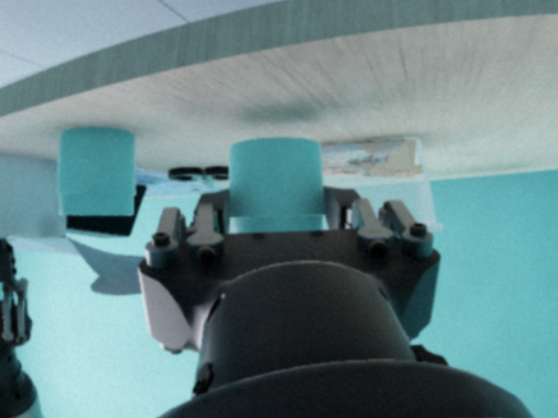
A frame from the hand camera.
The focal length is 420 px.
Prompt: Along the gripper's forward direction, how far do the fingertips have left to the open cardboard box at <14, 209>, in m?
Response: For the fingertips to be even with the open cardboard box at <14, 209>, the arm must advance 0.063 metres.

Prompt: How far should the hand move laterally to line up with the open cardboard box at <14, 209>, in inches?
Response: In the left-right direction, the open cardboard box at <14, 209> is displaced from the claw by 8.3 inches left.

